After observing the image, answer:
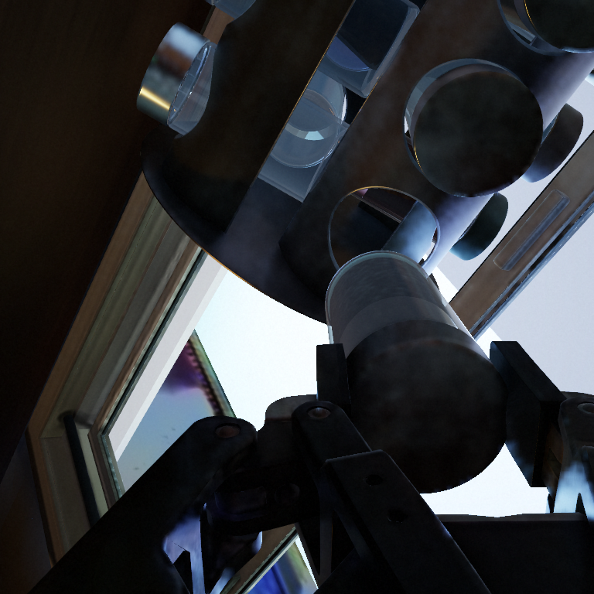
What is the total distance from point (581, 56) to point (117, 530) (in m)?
0.217

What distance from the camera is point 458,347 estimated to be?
0.144 metres

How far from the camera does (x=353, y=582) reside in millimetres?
84

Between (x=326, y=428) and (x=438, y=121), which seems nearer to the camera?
(x=326, y=428)

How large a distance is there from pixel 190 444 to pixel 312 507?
0.029m

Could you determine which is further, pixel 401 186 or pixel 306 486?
pixel 401 186

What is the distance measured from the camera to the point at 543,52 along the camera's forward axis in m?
0.213

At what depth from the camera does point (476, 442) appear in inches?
5.98

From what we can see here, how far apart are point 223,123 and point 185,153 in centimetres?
2.6

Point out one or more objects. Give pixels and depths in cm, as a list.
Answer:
- spice jar (473,102): 20.0 cm

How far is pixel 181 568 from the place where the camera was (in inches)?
3.98

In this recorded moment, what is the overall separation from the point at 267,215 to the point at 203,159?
0.056 m

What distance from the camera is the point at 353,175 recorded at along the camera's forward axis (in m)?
0.253

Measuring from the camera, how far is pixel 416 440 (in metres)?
0.152

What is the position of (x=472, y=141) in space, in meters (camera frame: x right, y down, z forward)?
(0.060, -0.052, 0.206)

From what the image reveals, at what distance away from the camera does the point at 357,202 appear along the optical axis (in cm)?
39.9

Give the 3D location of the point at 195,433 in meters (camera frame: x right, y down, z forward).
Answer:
(-0.020, 0.026, 0.117)

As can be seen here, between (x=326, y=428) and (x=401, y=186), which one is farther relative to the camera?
(x=401, y=186)
